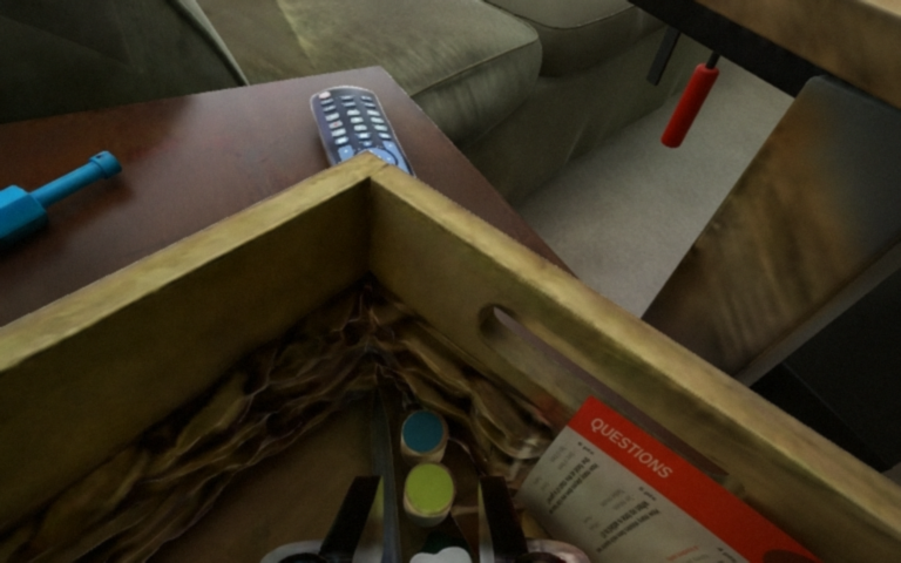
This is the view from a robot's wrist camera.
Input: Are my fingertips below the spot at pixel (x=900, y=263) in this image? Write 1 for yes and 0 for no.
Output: 1
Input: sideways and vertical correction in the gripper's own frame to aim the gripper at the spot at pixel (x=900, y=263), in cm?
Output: 24.8 cm right, 6.9 cm up
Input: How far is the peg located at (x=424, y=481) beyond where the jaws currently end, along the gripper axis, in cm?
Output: 4.2 cm
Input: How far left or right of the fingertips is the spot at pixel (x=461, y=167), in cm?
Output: 1.3 cm right
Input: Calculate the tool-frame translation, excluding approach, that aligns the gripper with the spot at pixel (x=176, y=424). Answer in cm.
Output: 7.1 cm left, 2.1 cm up
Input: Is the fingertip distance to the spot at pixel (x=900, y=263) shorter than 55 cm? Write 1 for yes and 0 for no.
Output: 1
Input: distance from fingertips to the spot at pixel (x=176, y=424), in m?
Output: 0.075 m
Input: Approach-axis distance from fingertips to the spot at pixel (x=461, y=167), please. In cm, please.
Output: 21.9 cm
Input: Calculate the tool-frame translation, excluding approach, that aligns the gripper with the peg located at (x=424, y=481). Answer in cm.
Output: 0.4 cm left, 1.1 cm down
